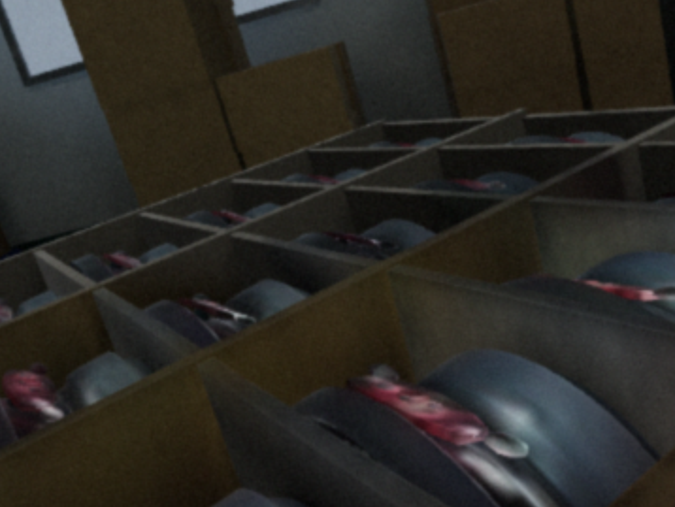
[request] Depth comparison between the point at (x=506, y=417) and the point at (x=125, y=366): which is farther?
A) the point at (x=506, y=417)
B) the point at (x=125, y=366)
[reply] B
[request] Please tell me the depth of the point at (x=621, y=276) as seen from the camera.
A) 4.8 cm
B) 35.7 cm
C) 9.3 cm
D) 18.2 cm
[reply] C
[request] the depth at the point at (x=591, y=255)?
A) 112.7 cm
B) 11.2 cm
C) 52.1 cm
D) 24.1 cm
[reply] B
[request] The point at (x=149, y=336) — depth?
A) 5.1 cm
B) 11.0 cm
C) 2.3 cm
[reply] B
[request] Which is more close to camera, the point at (x=608, y=146) or the point at (x=219, y=470)?
A) the point at (x=219, y=470)
B) the point at (x=608, y=146)
[reply] A
[request] Straight-line distance, the point at (x=219, y=470) to the point at (x=621, y=276)?
A) 2.9 cm
B) 6.0 cm
[reply] B
